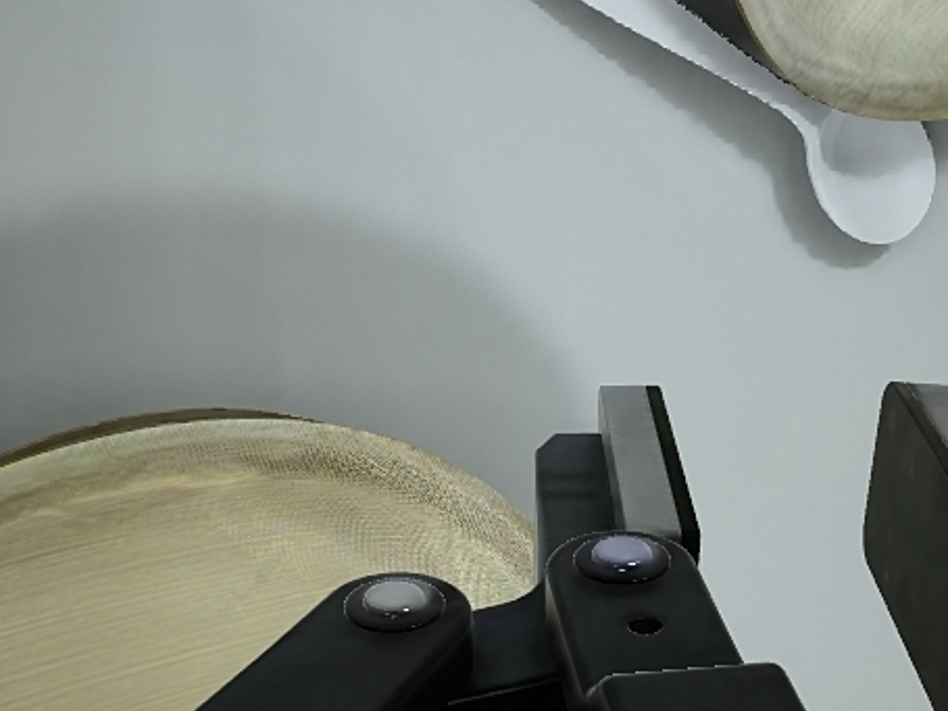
Work out how far the gripper fingertips are from the white plastic spoon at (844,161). Answer in centimetres. Round it.

approximately 26 cm

Robot, is pixel (655,11) under 10 cm from your finger tips? Yes or no?

no

Project the fingertip-to-pixel (742,151) vector onto the approach axis: how long is it (centimetres)? Round it.

approximately 23 cm

